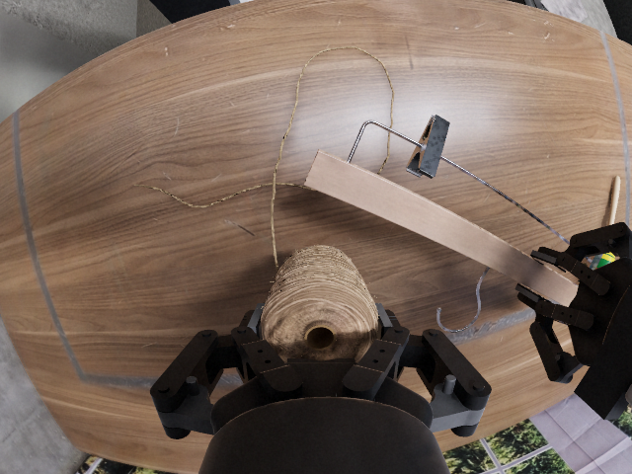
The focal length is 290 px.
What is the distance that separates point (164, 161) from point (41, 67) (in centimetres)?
74.4

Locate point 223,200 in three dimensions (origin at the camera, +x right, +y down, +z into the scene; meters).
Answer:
(-0.101, -0.039, 0.310)

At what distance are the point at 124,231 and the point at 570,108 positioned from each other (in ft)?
2.101

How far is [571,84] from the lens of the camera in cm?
28.0

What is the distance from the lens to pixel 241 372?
0.140 meters

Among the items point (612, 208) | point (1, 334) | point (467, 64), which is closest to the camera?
point (467, 64)

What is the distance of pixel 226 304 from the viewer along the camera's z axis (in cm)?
33.4

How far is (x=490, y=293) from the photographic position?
13.32 inches

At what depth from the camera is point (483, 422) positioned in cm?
39.0

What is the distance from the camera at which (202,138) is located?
295 mm

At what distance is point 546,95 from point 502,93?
0.286 ft

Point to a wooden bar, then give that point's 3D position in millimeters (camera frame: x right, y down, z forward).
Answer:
(446, 226), at (102, -8, 213)

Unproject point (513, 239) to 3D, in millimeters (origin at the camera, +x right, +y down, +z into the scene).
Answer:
(259, 3, 324)

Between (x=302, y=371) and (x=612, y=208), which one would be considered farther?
(x=612, y=208)

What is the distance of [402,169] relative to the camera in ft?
1.004

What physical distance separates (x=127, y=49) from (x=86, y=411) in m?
0.630

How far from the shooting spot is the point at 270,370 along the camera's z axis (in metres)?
0.104

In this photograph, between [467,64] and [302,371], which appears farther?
[467,64]
